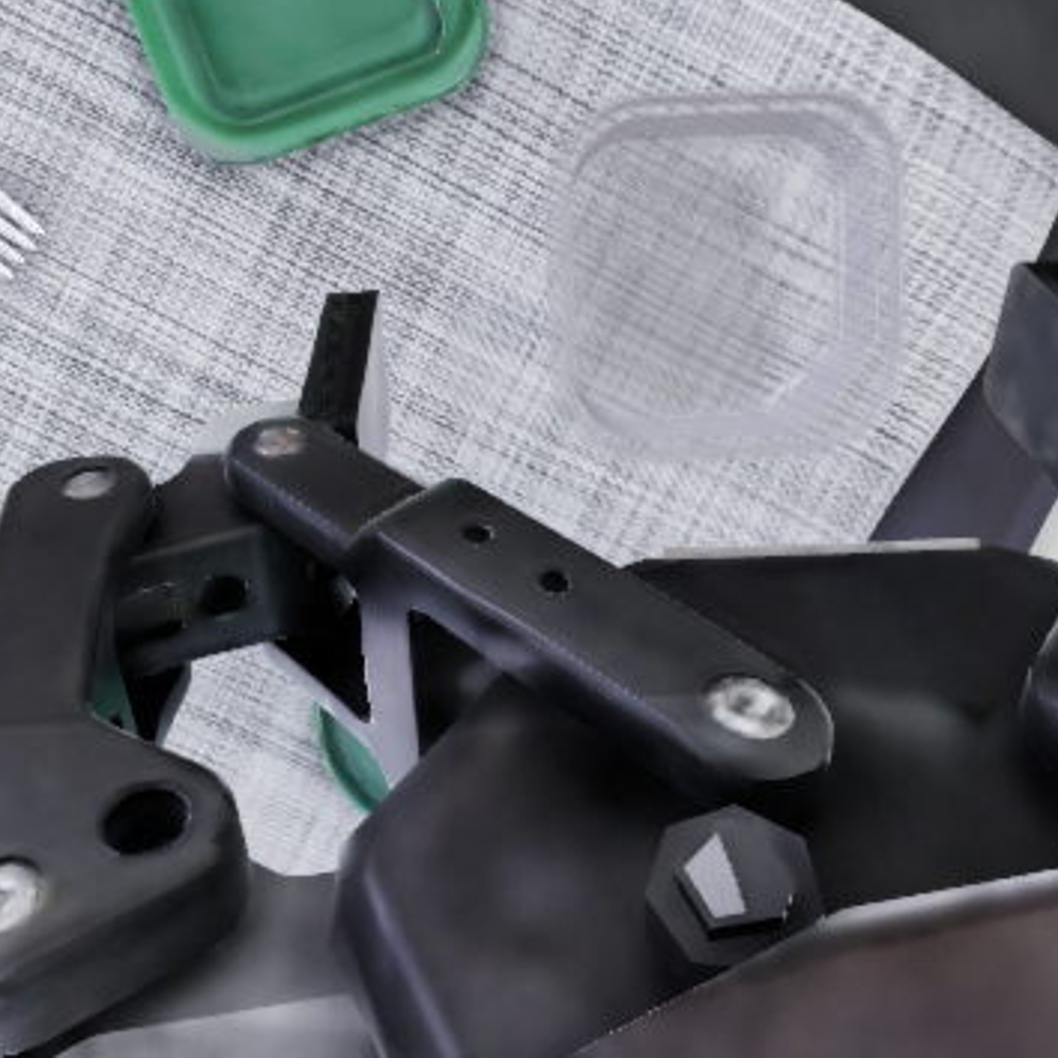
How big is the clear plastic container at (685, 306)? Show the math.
Actual size ≈ 9.2 cm
Edges: (722, 87), (731, 459)
Apparent size = √((731 − 722)² + (459 − 87)²) = 372 px
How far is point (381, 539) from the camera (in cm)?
9.5
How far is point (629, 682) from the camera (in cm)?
7.9
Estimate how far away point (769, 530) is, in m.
0.327
